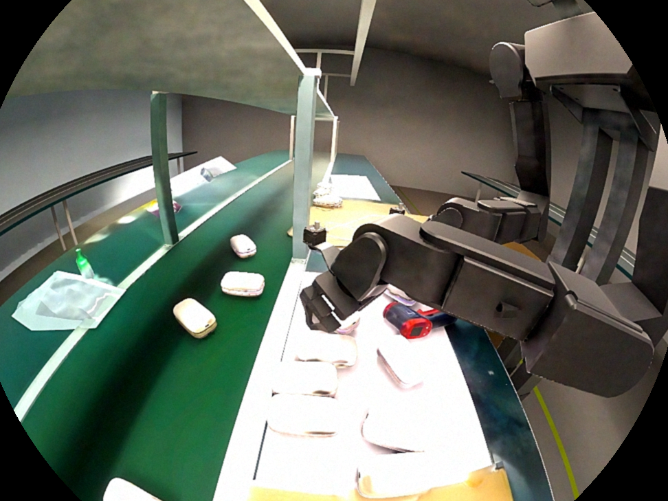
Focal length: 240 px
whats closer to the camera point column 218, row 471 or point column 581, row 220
point column 218, row 471
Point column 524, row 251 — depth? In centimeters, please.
102.5 cm
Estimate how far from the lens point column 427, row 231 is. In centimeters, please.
21.8 cm
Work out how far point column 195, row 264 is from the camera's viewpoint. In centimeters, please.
59.7 cm
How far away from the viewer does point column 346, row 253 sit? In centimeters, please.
27.2 cm
